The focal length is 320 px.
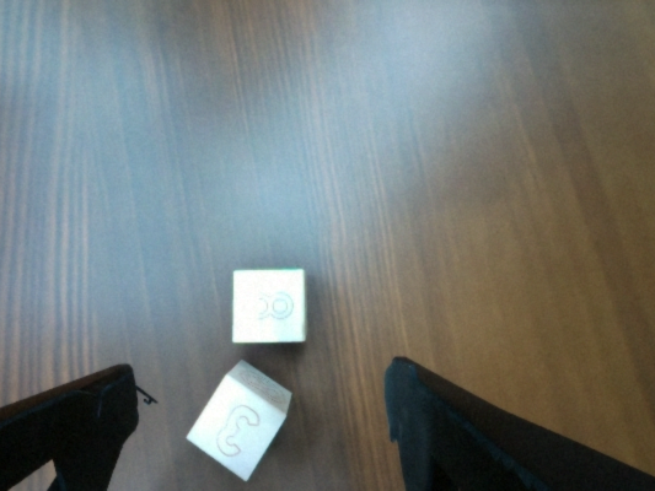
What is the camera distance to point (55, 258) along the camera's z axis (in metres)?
0.16

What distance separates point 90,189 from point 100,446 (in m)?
0.15

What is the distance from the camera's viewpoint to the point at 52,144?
0.562ft

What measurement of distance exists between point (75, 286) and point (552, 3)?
0.30 m

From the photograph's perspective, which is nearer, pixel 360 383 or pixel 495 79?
pixel 360 383

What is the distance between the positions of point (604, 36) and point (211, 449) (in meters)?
0.28

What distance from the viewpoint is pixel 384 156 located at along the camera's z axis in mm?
175

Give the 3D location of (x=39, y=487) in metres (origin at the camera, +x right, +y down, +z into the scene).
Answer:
(-0.141, 0.118, 0.150)

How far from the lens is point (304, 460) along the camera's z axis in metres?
0.16

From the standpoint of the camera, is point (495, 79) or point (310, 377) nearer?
point (310, 377)

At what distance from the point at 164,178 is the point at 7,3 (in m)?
0.15

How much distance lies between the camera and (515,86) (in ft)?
0.60

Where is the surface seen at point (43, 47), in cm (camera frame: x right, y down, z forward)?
(-16.4, -11.5, 17.8)

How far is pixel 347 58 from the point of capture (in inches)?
7.15

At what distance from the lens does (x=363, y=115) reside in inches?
7.00

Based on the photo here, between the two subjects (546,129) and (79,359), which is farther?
(546,129)

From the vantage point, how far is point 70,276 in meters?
0.16
